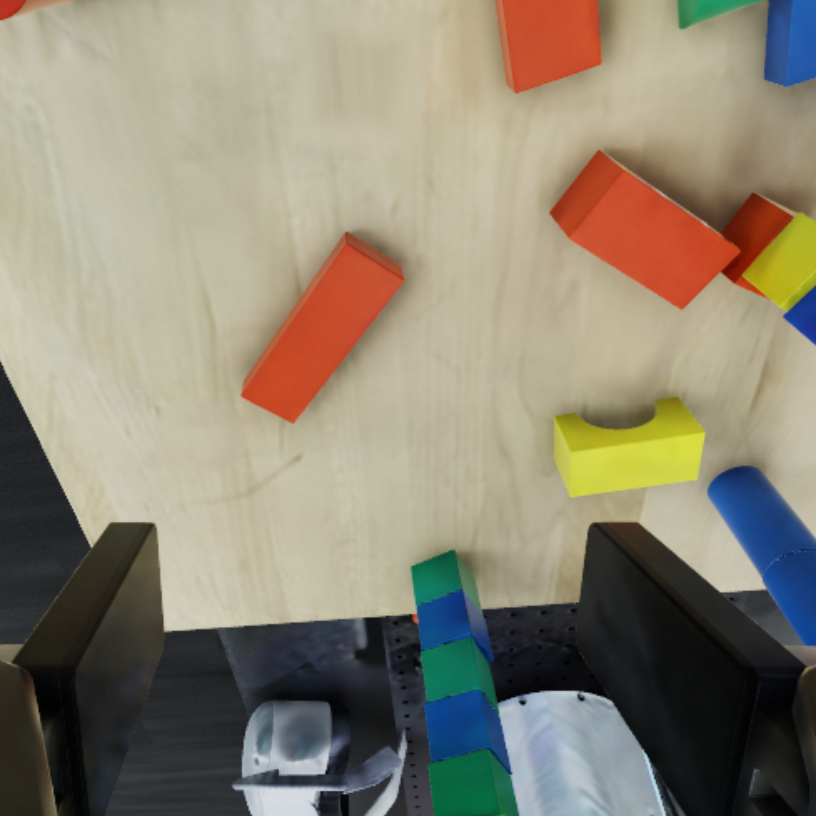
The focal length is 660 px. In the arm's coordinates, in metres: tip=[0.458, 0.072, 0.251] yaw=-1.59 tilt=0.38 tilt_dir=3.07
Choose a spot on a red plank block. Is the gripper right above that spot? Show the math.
Red plank block: pixel (543, 2)
Going straight down, the gripper lands at: (345, 186)
Offset right in the picture ≈ 0.063 m
Offset up in the picture ≈ 0.064 m
Picture right, in the arm's axes = (cos(yaw), sin(yaw)) = (cos(-1.59), sin(-1.59)) = (-0.019, -1.000)
Picture up, in the arm's axes = (-sin(yaw), cos(yaw)) = (1.000, -0.019)
Move = offset right · picture right + offset up · picture up = 0.063 · (-0.019, -1.000) + 0.064 · (1.000, -0.019) = (0.063, -0.064) m
New position = tip + move = (0.458, 0.072) + (0.063, -0.064) = (0.521, 0.008) m
Distance to move = √(0.063² + (-0.064)²) = 0.090 m
Lined up (within 0.02 m)? 0.090 ≥ 0.02, so no
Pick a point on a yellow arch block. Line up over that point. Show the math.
Yellow arch block: pixel (673, 429)
Going straight down, the gripper lands at: (345, 186)
Offset right in the picture ≈ 0.155 m
Offset up in the picture ≈ -0.102 m
Picture right, in the arm's axes = (cos(yaw), sin(yaw)) = (cos(-1.59), sin(-1.59)) = (-0.019, -1.000)
Picture up, in the arm's axes = (-sin(yaw), cos(yaw)) = (1.000, -0.019)
Move = offset right · picture right + offset up · picture up = 0.155 · (-0.019, -1.000) + (-0.102) · (1.000, -0.019) = (-0.105, -0.153) m
New position = tip + move = (0.458, 0.072) + (-0.105, -0.153) = (0.353, -0.081) m
Distance to move = √((-0.105)² + (-0.153)²) = 0.186 m
Lined up before moving (within 0.02 m)? 0.186 ≥ 0.02, so no
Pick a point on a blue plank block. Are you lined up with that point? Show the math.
Blue plank block: pixel (813, 12)
Going straight down, the gripper lands at: (345, 186)
Offset right in the picture ≈ 0.151 m
Offset up in the picture ≈ 0.062 m
Picture right, in the arm's axes = (cos(yaw), sin(yaw)) = (cos(-1.59), sin(-1.59)) = (-0.019, -1.000)
Picture up, in the arm's axes = (-sin(yaw), cos(yaw)) = (1.000, -0.019)
Move = offset right · picture right + offset up · picture up = 0.151 · (-0.019, -1.000) + 0.062 · (1.000, -0.019) = (0.059, -0.152) m
New position = tip + move = (0.458, 0.072) + (0.059, -0.152) = (0.517, -0.080) m
Distance to move = √(0.059² + (-0.152)²) = 0.163 m
Lined up (within 0.02 m)? 0.163 ≥ 0.02, so no
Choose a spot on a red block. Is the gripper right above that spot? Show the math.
Red block: pixel (292, 381)
Going straight down, the gripper lands at: (345, 186)
Offset right in the picture ≈ -0.022 m
Offset up in the picture ≈ -0.084 m
Picture right, in the arm's axes = (cos(yaw), sin(yaw)) = (cos(-1.59), sin(-1.59)) = (-0.019, -1.000)
Picture up, in the arm's axes = (-sin(yaw), cos(yaw)) = (1.000, -0.019)
Move = offset right · picture right + offset up · picture up = -0.022 · (-0.019, -1.000) + (-0.084) · (1.000, -0.019) = (-0.084, 0.024) m
New position = tip + move = (0.458, 0.072) + (-0.084, 0.024) = (0.374, 0.096) m
Distance to move = √((-0.084)² + 0.024²) = 0.087 m
Lined up (within 0.02 m)? 0.087 ≥ 0.02, so no
